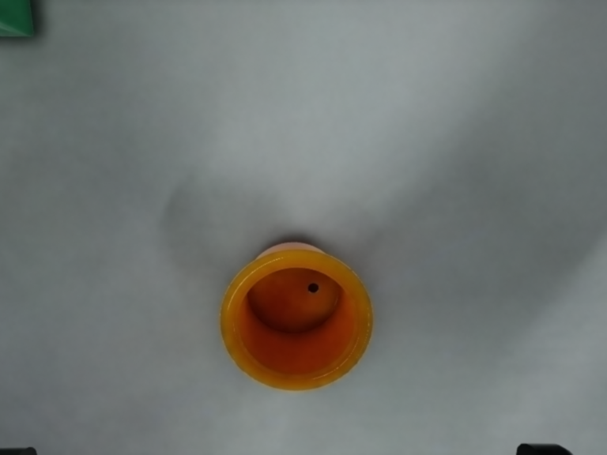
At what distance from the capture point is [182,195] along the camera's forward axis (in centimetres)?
13.1

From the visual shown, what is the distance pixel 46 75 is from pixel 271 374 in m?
0.14

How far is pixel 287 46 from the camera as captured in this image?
0.403 feet

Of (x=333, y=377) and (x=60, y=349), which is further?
(x=60, y=349)

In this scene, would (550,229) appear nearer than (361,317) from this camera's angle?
No

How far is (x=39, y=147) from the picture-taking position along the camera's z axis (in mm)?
123

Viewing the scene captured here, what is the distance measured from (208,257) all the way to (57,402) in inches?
4.05

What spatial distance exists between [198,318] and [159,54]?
10.8cm

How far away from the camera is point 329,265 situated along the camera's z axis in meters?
0.10

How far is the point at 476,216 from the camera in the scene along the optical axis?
0.465 ft

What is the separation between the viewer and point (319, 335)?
135 mm

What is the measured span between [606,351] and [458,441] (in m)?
0.08

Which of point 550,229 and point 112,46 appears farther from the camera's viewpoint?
point 550,229

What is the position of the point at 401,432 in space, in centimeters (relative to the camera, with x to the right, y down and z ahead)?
(4.6, 9.8, 16.1)

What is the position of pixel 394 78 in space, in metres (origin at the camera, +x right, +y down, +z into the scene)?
(0.034, -0.056, 0.128)

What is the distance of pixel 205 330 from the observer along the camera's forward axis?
0.14 metres

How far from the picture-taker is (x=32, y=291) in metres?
0.14

